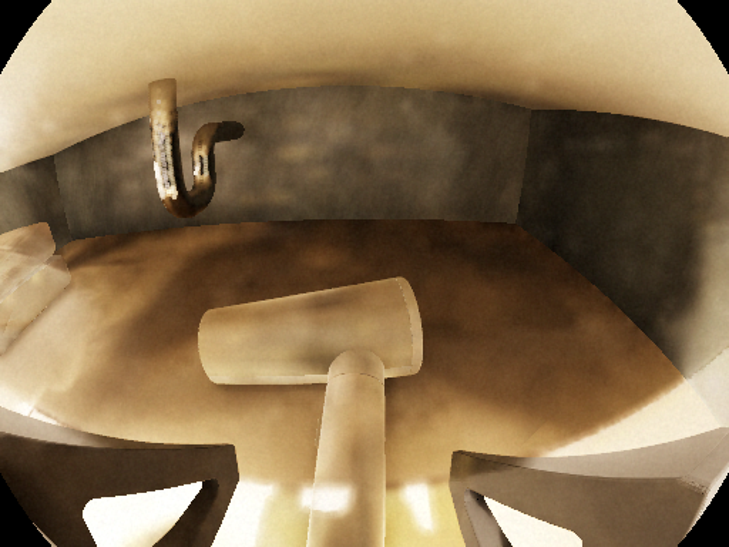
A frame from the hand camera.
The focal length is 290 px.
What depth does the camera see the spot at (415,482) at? Roughly 134 millimetres.
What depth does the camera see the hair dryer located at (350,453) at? Roughly 114 millimetres.
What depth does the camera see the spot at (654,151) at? Roughly 193 millimetres.
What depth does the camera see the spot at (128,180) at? Roughly 455 millimetres.
